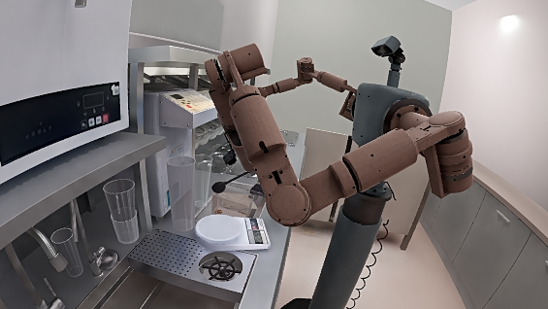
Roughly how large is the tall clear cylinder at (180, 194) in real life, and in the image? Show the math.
True size: about 23.0 cm
Edges: (180, 156), (180, 231)
Size in the image = 231 - 156 = 75 px
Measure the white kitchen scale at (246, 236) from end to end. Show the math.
True size: about 22.1 cm
Edges: (193, 232), (266, 232)
Size in the image = 266 - 193 = 73 px
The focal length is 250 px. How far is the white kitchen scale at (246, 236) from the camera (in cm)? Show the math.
Distance from the camera = focal length * true size / size in the image = 250 * 22.1 / 73 = 75.7 cm
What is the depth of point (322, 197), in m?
0.418
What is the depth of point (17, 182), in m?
0.266
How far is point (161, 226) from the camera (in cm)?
74.5
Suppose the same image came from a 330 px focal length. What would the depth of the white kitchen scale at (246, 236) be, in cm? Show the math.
Distance from the camera = focal length * true size / size in the image = 330 * 22.1 / 73 = 99.9 cm
